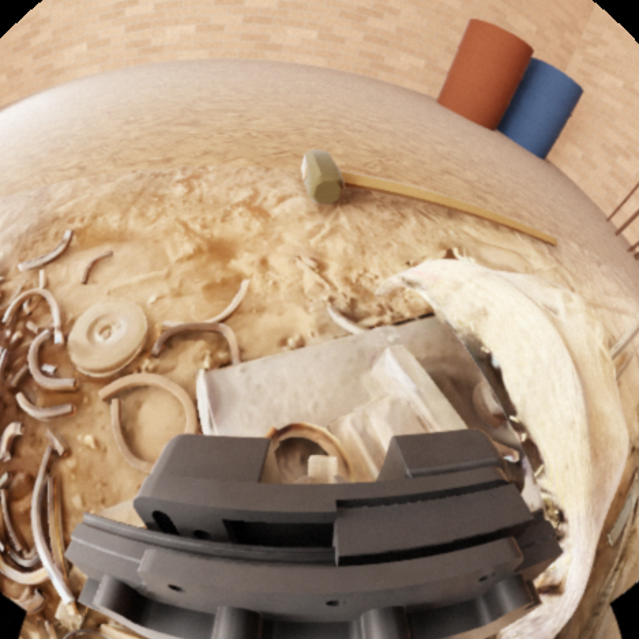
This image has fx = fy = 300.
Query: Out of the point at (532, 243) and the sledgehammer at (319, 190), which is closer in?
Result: the sledgehammer at (319, 190)
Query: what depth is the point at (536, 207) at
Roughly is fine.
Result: 84 centimetres
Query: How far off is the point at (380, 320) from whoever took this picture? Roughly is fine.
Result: 37 centimetres
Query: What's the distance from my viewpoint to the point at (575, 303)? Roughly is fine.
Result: 21 centimetres
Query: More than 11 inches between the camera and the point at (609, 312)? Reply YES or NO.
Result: YES
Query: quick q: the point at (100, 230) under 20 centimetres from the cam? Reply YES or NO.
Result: NO
